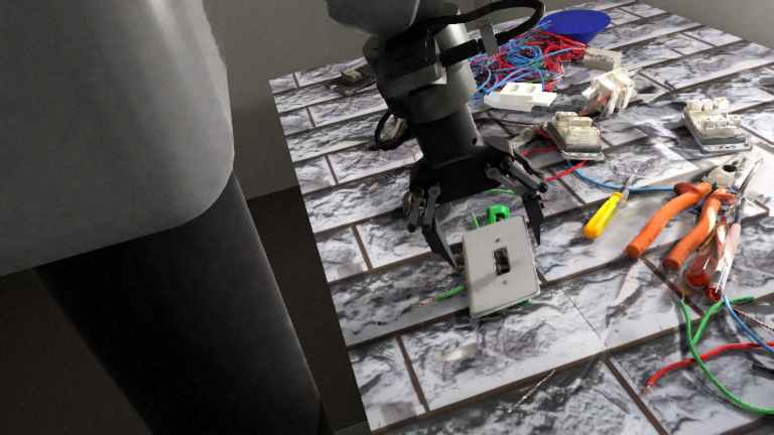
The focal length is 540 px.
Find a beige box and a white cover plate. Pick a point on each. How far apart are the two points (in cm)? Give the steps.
Beige box: at (591, 54), depth ≈ 87.4 cm
White cover plate: at (492, 296), depth ≈ 50.2 cm
Difference across the image ≈ 40.9 cm
Depth difference = 87.4 - 50.2 = 37.2 cm
Distance = sqrt(difference across the image^2 + depth difference^2) = sqrt(40.9^2 + 37.2^2) = 55.3 cm
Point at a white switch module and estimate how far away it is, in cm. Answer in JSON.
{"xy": [602, 86], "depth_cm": 72.5}
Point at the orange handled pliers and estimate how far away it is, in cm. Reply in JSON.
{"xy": [685, 246], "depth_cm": 51.3}
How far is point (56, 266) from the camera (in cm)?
28.2
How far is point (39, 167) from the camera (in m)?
0.203
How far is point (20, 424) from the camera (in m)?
1.427
